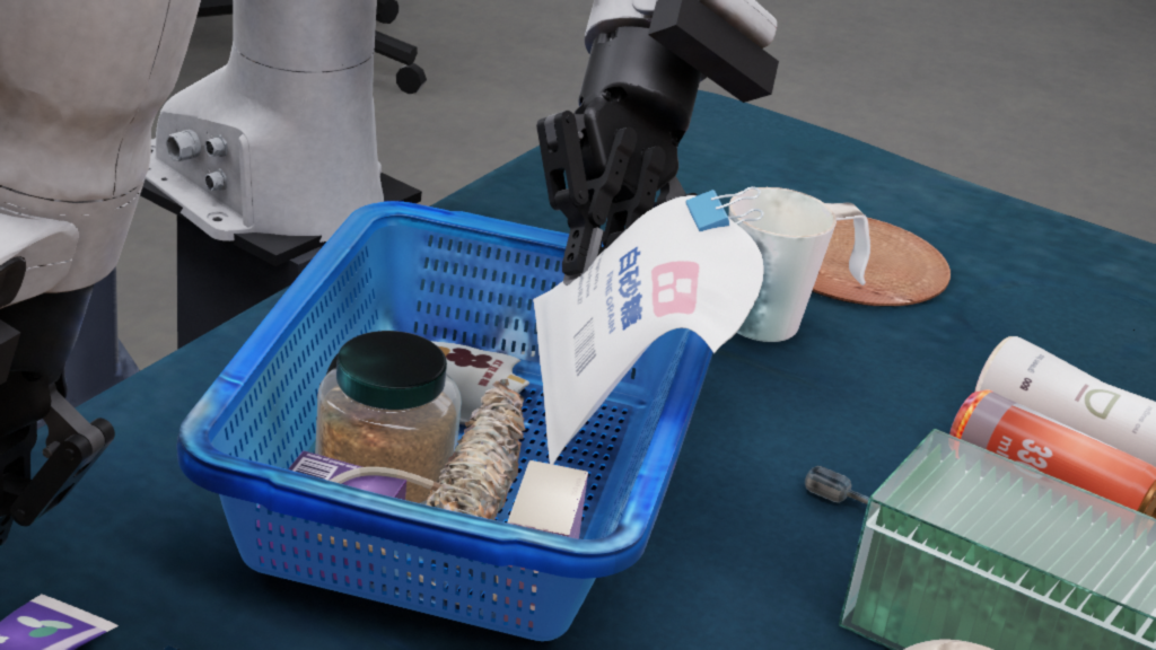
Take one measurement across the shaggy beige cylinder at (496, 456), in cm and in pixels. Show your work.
Physical size ≈ 4.1 cm
Edge pixels: (460, 439), (517, 467)
Apparent size = √((517 − 460)² + (467 − 439)²) = 64 px
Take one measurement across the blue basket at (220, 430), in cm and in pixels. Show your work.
Physical size ≈ 27.6 cm
Edge pixels: (232, 358), (674, 467)
Apparent size = √((674 − 232)² + (467 − 358)²) = 455 px
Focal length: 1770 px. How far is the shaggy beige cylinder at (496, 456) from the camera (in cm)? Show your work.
Distance = focal length × physical size / apparent size = 1770 × 4.1 / 64 = 113.4 cm
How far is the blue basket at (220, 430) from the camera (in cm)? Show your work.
Distance = focal length × physical size / apparent size = 1770 × 27.6 / 455 = 107.4 cm
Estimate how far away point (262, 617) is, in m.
1.023
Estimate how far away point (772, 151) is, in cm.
166.4
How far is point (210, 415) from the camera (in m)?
1.013
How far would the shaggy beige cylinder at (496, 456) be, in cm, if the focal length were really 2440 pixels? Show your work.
Distance = focal length × physical size / apparent size = 2440 × 4.1 / 64 = 156.3 cm
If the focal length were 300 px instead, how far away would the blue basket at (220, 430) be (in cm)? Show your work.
Distance = focal length × physical size / apparent size = 300 × 27.6 / 455 = 18.2 cm
